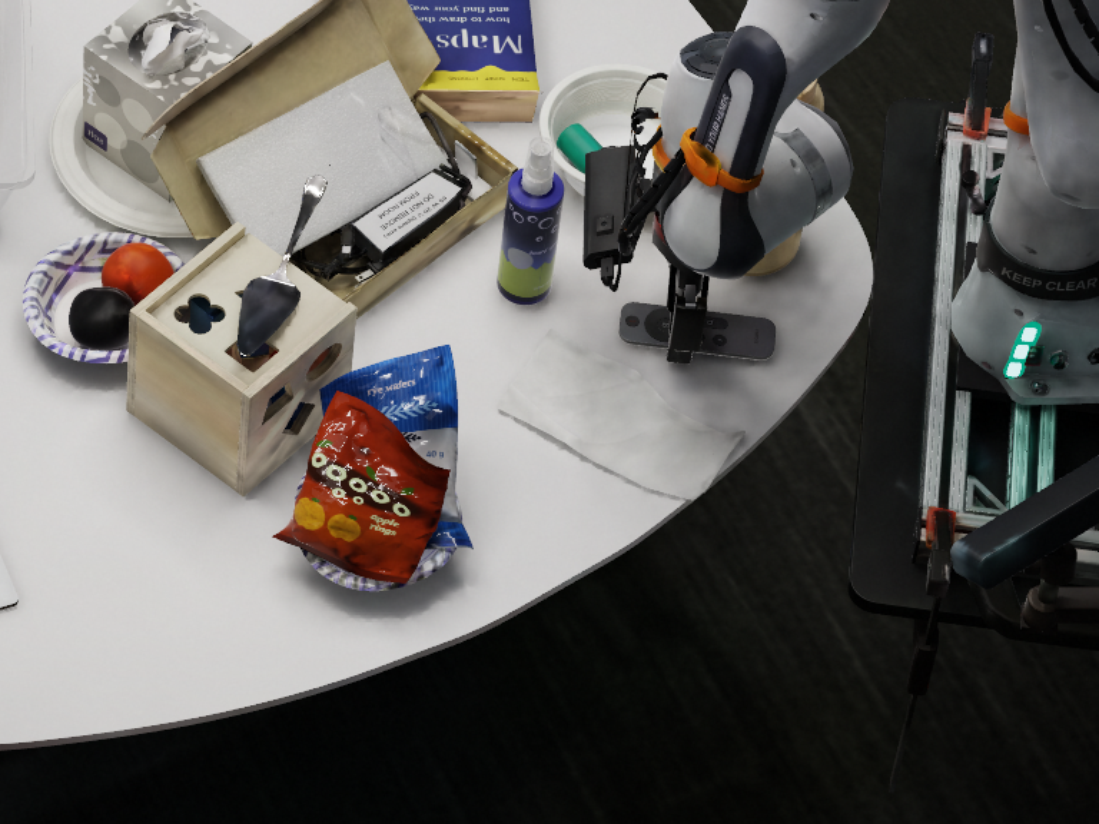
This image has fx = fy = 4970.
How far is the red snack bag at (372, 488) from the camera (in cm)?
427.4
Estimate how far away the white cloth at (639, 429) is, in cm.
458.2
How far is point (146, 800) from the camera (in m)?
5.082
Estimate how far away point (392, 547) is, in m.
4.257
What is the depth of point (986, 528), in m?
3.795
